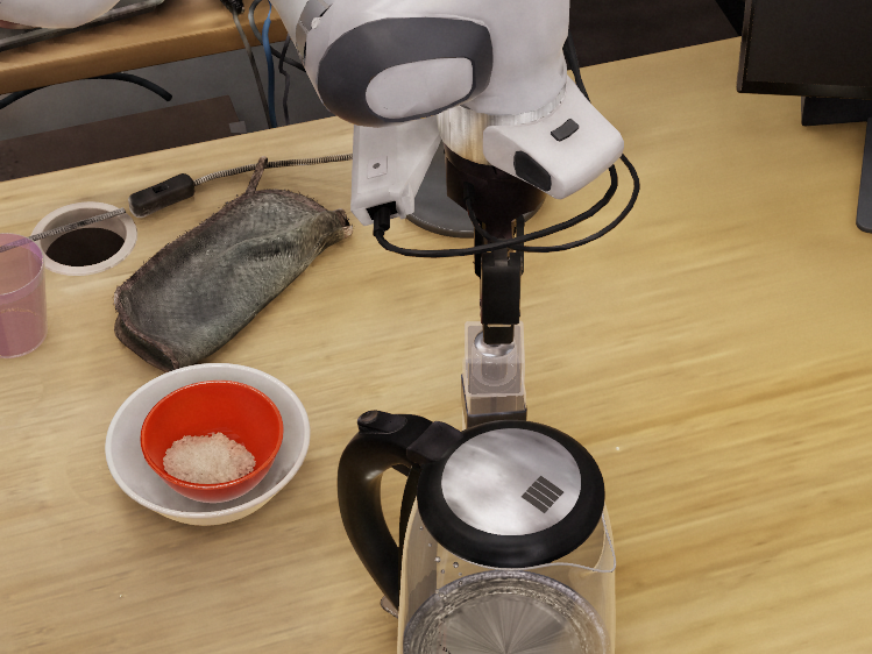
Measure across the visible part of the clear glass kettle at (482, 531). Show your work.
True span ≈ 19.9 cm
Opposite edges: (346, 531), (612, 531)
Span in pixels = 612 − 346 = 266 px
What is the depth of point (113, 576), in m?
1.580
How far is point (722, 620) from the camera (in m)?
1.576
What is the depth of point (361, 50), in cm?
127.0
